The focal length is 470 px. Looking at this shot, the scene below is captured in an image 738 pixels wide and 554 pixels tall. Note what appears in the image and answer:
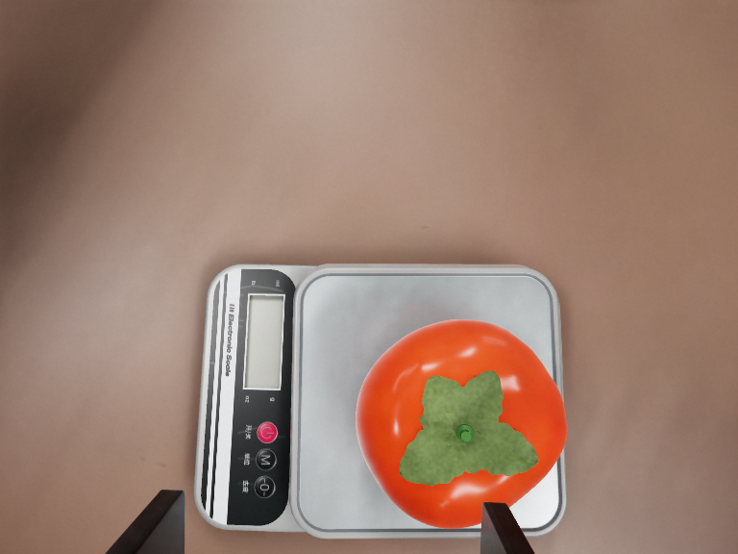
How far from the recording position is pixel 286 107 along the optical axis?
307mm

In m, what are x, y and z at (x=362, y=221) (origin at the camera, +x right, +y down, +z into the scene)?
(-0.004, -0.035, 0.298)

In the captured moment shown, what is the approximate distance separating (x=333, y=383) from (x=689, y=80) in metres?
0.314

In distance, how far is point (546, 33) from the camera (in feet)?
1.050

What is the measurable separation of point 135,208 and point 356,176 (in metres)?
0.142

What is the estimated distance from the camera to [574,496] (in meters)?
0.281

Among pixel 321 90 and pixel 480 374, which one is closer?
pixel 480 374

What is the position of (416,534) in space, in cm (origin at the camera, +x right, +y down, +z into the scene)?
(2.4, 13.2, 23.8)

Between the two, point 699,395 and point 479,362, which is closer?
point 479,362

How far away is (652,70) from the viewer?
0.319 m

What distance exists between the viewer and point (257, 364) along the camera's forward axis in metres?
0.263

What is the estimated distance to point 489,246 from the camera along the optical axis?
0.982ft

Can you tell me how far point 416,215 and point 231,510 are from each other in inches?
7.98

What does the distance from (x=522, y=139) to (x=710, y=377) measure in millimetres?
192

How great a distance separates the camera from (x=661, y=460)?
28.6cm

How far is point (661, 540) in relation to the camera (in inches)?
11.02

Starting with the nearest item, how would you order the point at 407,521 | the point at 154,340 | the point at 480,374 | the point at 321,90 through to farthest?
the point at 480,374 < the point at 407,521 < the point at 154,340 < the point at 321,90
